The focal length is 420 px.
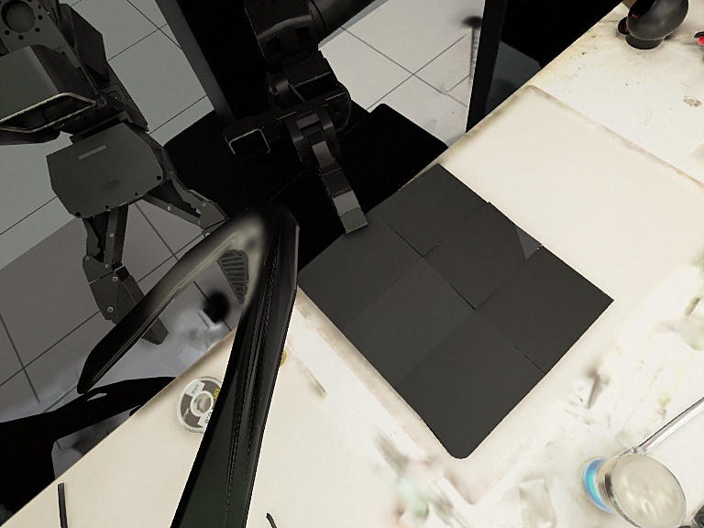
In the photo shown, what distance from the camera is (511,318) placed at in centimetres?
46.0

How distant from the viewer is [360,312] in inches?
18.51

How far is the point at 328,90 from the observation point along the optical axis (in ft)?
2.01

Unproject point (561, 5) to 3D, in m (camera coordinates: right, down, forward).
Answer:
(0.495, -0.612, 0.994)

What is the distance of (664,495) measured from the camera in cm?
32.4

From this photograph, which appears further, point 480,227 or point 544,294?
point 480,227

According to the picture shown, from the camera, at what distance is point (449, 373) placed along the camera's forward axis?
44.6 centimetres

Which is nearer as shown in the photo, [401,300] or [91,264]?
[91,264]

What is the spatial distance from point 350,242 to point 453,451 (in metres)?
0.25

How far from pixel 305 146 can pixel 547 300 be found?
1.128ft

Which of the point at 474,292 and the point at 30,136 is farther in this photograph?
the point at 474,292

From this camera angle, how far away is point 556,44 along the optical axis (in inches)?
42.07

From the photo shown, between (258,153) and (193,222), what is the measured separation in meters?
0.26

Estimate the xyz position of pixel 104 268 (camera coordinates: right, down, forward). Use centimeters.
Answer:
(-20.9, 0.4, 35.7)

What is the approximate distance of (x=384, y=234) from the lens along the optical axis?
0.50 meters

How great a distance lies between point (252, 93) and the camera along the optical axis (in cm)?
105.3

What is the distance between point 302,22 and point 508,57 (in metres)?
0.89
